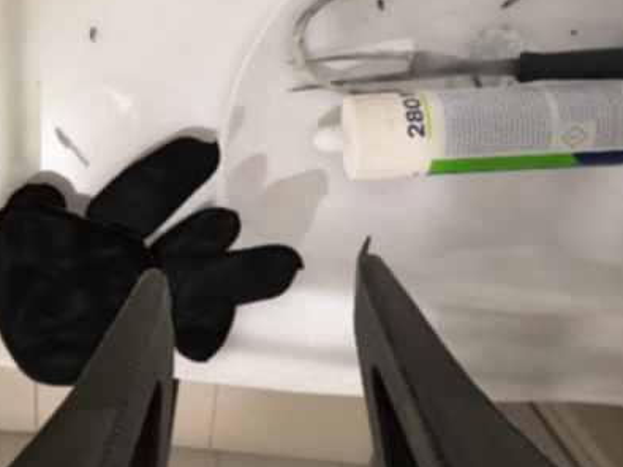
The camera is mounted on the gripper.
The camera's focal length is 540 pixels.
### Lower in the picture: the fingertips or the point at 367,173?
In the picture, the fingertips appear lower than the point at 367,173.

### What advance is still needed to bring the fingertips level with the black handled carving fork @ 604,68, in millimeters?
Looks like 197 mm.

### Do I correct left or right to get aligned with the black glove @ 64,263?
I'd say left.

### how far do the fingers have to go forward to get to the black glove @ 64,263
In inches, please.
The black glove @ 64,263 is 3.6 in ahead.

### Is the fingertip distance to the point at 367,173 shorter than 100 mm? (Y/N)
N

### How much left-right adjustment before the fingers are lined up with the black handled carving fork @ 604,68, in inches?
It's 7.7 in to the right.

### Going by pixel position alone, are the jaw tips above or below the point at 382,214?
The jaw tips appear below the point at 382,214 in the image.

